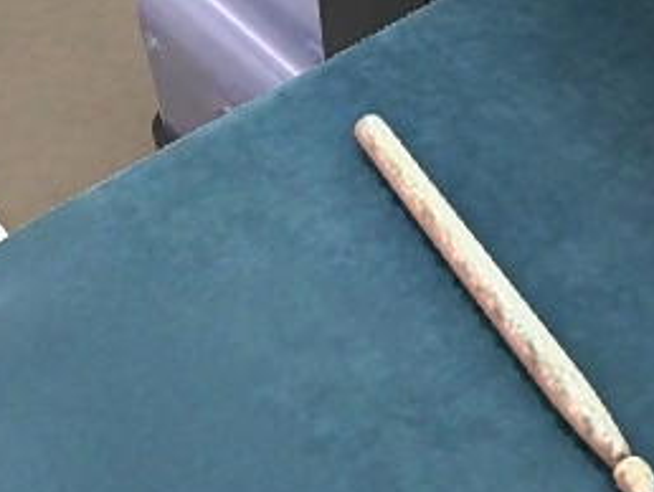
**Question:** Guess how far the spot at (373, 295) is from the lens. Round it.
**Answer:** Somewhere near 58 centimetres.

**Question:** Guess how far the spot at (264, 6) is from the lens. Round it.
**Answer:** Somewhere near 127 centimetres.

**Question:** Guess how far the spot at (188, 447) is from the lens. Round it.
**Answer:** Somewhere near 54 centimetres.

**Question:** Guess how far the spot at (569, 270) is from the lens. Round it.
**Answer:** Somewhere near 58 centimetres.

